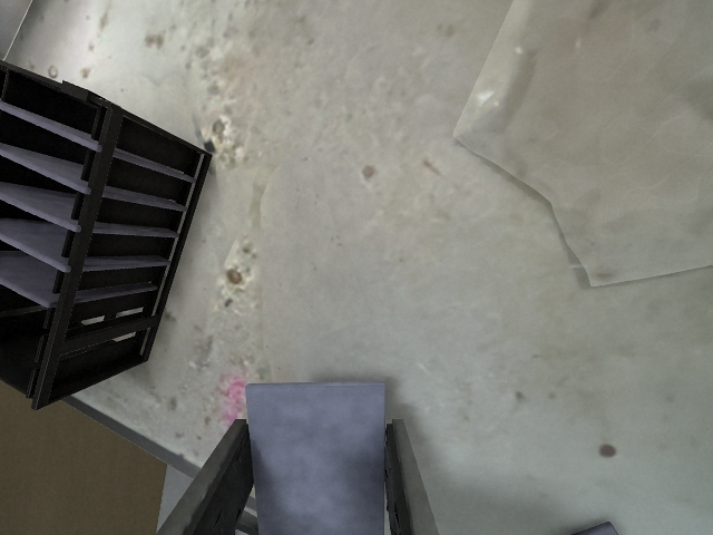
- Work out how far pixel [287, 484] is from pixel [214, 527]. Answer in centimeters. Tell me briefly.
- The distance of pixel [287, 484] from pixel [214, 527] is about 2.9 cm.
- Camera distance of pixel [74, 276], in centimeters? Answer in a sentence.
- The distance from the camera to pixel [74, 276] comes out to 10.2 cm.
- Based on this photo, what's the distance between pixel [69, 119] and pixel [303, 450], in centimeters? Tell me briefly.
- Pixel [69, 119] and pixel [303, 450] sit about 18.2 cm from each other.
- Of pixel [64, 350] and pixel [214, 527], which sits deeper in the scene? Answer in a sentence.
- When pixel [64, 350] and pixel [214, 527] are compared by camera distance, the farther is pixel [64, 350].
- What depth does the camera see pixel [69, 119] at, in centimeters? Tell me briefly.
- The z-distance from the camera to pixel [69, 119] is 12.2 cm.
- What's the distance to pixel [287, 484] from the camera position, in centimeters? Tell me briefly.
- Pixel [287, 484] has a depth from the camera of 9.1 cm.
- I'd like to know which is nearer the camera: pixel [303, 450] or pixel [13, 207]. Answer in a sentence.
- Between pixel [303, 450] and pixel [13, 207], the one closer to the camera is pixel [303, 450].
